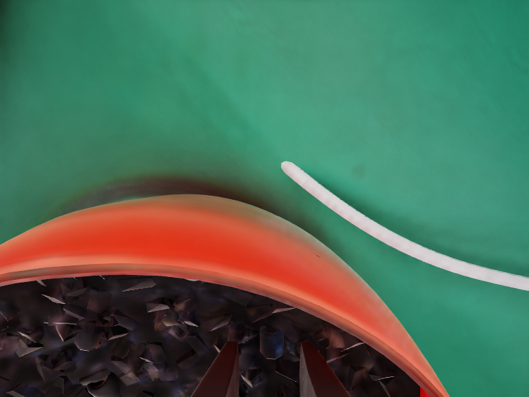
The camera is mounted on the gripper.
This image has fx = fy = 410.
Question: How far the fingers are from the surface at column 120, row 296?
Answer: 4.5 cm

Question: How far should I advance the hand so its fingertips are level with the dark flake at pixel column 112, row 384?
Answer: 1.2 cm

Question: Which way, and how far, should the hand shift sideways to be centered on the dark flake at pixel column 112, row 384?
Answer: left: 5.1 cm

Question: Sideways, where's the surface at column 188, row 328 compared to the fingertips?
Answer: left: 2.4 cm

Question: Question for the scene: gripper goes 2.1 cm ahead in its facing direction — is the surface at column 188, row 328 still beyond it?
Answer: no

Question: In the end effector frame, what up/down move lines me up with the surface at column 277, row 368?
Answer: down: 1.0 cm

